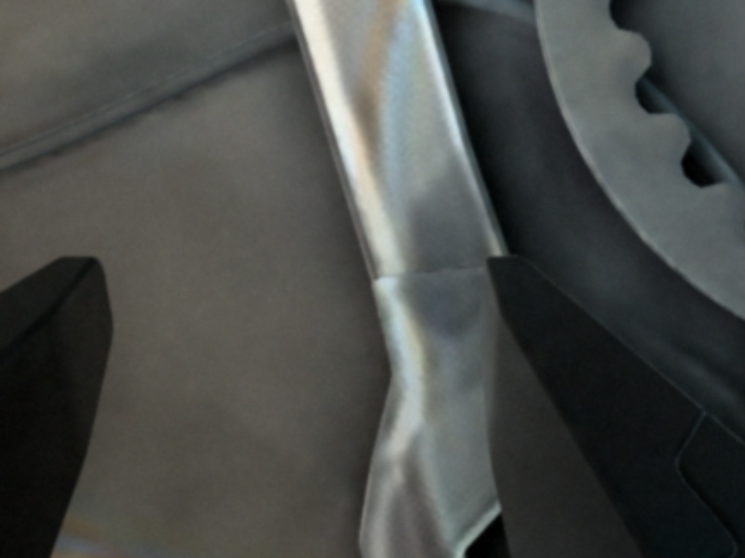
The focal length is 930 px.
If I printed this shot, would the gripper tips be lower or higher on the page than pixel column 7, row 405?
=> Higher.
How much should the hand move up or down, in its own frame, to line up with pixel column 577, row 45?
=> 15 mm up.
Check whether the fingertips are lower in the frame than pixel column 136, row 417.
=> No.
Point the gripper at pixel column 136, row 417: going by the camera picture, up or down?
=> Down.
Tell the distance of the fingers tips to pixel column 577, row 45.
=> 57 mm.
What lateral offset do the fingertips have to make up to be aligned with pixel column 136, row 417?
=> 27 mm left.
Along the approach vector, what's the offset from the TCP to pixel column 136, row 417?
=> 20 mm.
